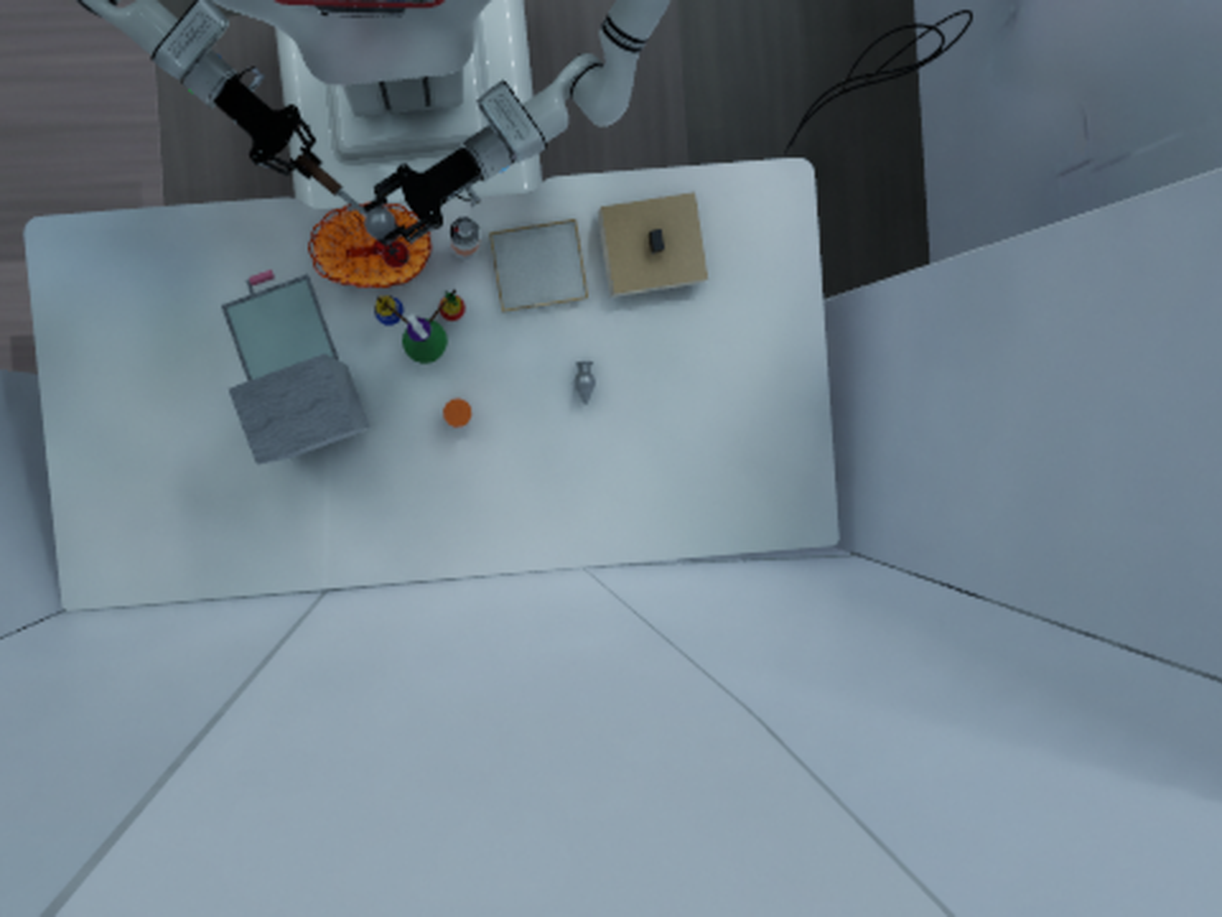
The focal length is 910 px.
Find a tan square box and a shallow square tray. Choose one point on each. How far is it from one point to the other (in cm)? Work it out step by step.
Tan square box: pixel (630, 238), depth ≈ 134.7 cm
Shallow square tray: pixel (553, 253), depth ≈ 137.9 cm
Difference across the image ≈ 11.1 cm
Depth difference = 137.9 − 134.7 = 3.2 cm
Distance = √(difference across the image² + depth difference²) = √(11.1² + 3.2²) = 11.6 cm
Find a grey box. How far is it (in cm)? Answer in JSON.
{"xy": [316, 396], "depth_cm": 117.2}
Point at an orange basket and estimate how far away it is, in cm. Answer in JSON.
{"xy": [332, 263], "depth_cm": 136.6}
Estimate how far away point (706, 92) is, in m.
2.115
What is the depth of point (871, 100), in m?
2.124
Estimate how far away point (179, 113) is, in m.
2.088
